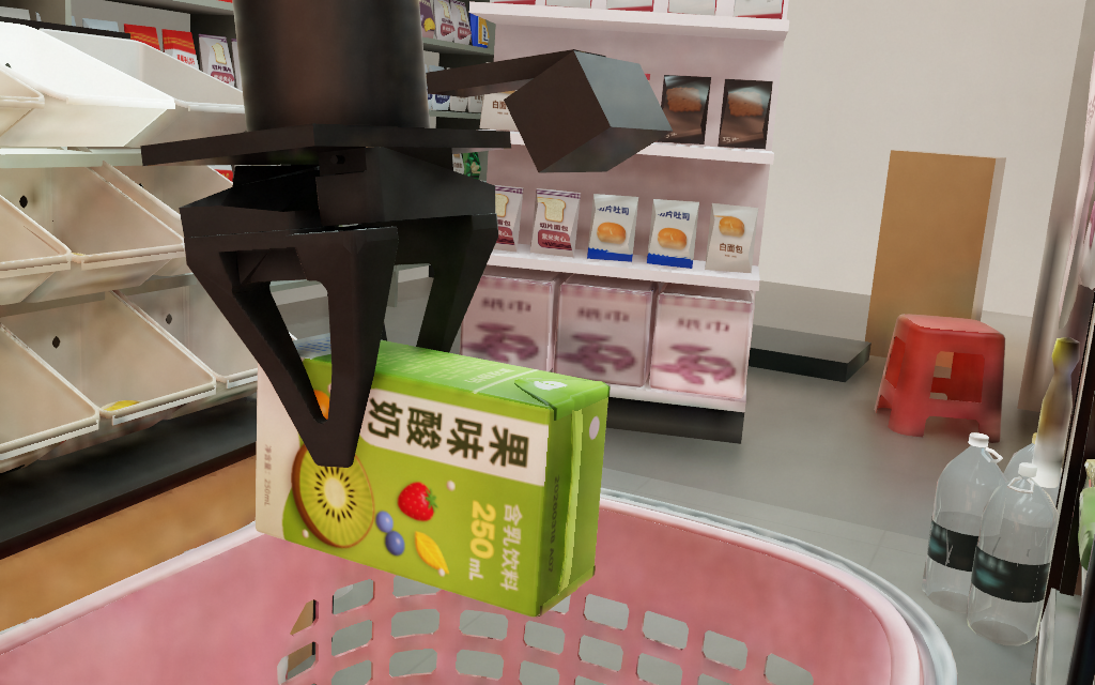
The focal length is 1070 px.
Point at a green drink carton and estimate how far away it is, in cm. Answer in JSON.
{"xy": [446, 485], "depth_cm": 31.5}
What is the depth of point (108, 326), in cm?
158.7
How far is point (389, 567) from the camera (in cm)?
33.1
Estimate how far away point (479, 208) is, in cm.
35.3
